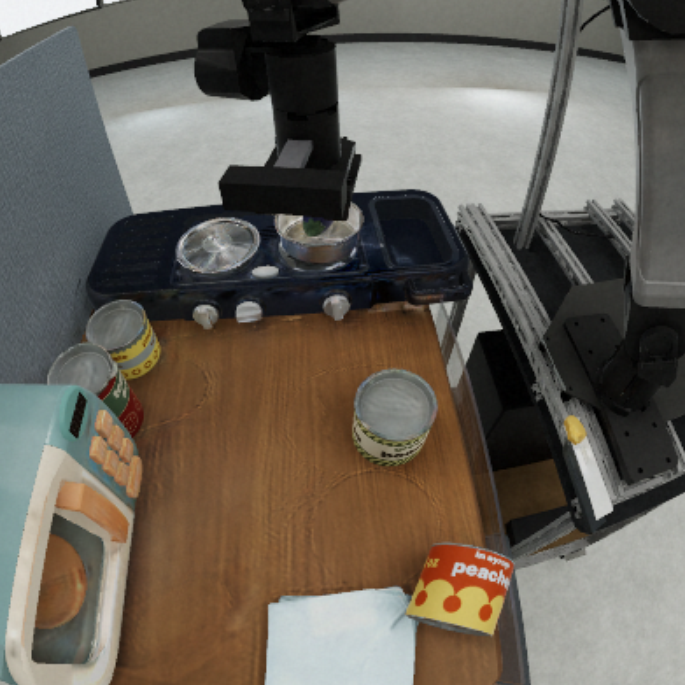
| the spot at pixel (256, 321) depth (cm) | 47.7 |
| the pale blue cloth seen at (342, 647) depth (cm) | 27.4 |
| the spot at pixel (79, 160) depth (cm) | 45.1 |
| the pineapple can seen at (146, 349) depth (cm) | 41.0 |
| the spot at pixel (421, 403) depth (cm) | 36.0 |
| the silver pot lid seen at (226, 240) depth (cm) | 47.8 |
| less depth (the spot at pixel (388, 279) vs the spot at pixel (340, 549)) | spot at pixel (340, 549) |
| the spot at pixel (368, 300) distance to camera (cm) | 47.9 |
